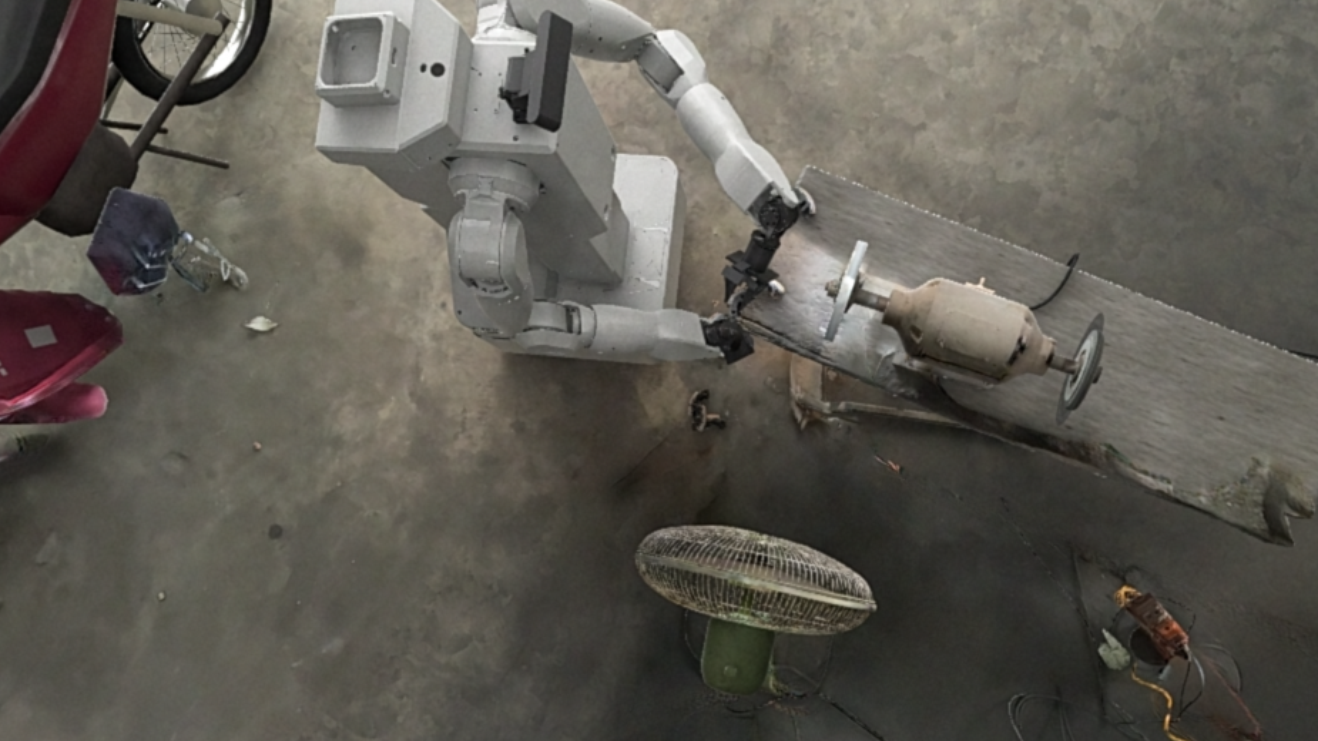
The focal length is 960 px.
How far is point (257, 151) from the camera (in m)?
2.86
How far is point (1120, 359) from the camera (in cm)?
200.5
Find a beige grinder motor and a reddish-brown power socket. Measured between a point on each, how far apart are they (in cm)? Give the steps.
Beige grinder motor: pixel (978, 341), depth ~ 182.2 cm
Reddish-brown power socket: pixel (1150, 634), depth ~ 224.1 cm
Gap across the image ~ 83.4 cm
Depth gap = 224.1 - 182.2 = 41.9 cm
Straight-line distance = sqrt(gap across the image**2 + depth gap**2) = sqrt(83.4**2 + 41.9**2) = 93.3 cm
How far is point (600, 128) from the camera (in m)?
1.81
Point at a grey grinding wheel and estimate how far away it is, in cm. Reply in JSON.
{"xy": [1093, 346], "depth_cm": 181.2}
